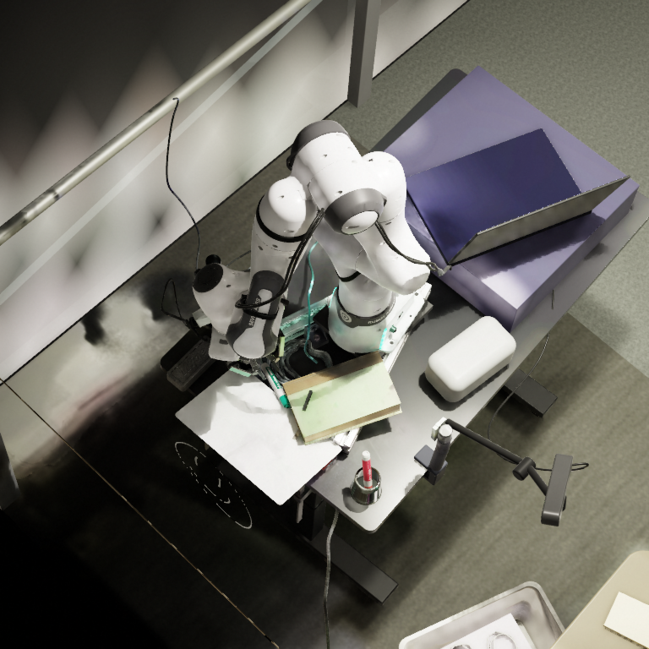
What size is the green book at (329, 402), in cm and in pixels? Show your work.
Real size ~ 21.8 cm
Edge pixels: (293, 415), (391, 381)
Size in pixels = sqrt((391 - 293)**2 + (415 - 381)**2) = 104 px
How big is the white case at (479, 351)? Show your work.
Real size ~ 19.7 cm
Edge pixels: (433, 386), (507, 331)
Size in pixels = sqrt((507 - 433)**2 + (386 - 331)**2) = 92 px
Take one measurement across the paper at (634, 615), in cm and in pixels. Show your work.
Real size ~ 8.6 cm
Edge pixels: (625, 637), (641, 602)
Size in pixels = sqrt((641 - 625)**2 + (637 - 602)**2) = 38 px
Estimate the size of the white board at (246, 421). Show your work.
Real size ~ 30.0 cm
Edge pixels: (206, 387), (311, 478)
Size in pixels = sqrt((311 - 206)**2 + (478 - 387)**2) = 139 px
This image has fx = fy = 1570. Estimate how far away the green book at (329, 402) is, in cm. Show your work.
Depth = focal length * real size / size in pixels = 1570 * 21.8 / 104 = 329.1 cm
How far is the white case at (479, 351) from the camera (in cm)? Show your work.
Depth = focal length * real size / size in pixels = 1570 * 19.7 / 92 = 336.2 cm
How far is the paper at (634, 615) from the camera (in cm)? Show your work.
Depth = focal length * real size / size in pixels = 1570 * 8.6 / 38 = 355.3 cm
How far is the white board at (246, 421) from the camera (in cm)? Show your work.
Depth = focal length * real size / size in pixels = 1570 * 30.0 / 139 = 338.8 cm
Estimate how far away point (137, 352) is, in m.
4.479
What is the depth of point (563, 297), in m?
3.518
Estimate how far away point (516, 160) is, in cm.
351.9
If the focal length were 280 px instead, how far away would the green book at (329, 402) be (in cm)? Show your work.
Depth = focal length * real size / size in pixels = 280 * 21.8 / 104 = 58.7 cm
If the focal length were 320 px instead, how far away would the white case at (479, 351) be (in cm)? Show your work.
Depth = focal length * real size / size in pixels = 320 * 19.7 / 92 = 68.5 cm
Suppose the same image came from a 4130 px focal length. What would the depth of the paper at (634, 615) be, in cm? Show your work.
Depth = focal length * real size / size in pixels = 4130 * 8.6 / 38 = 934.7 cm
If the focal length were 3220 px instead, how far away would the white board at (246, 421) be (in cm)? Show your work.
Depth = focal length * real size / size in pixels = 3220 * 30.0 / 139 = 695.0 cm
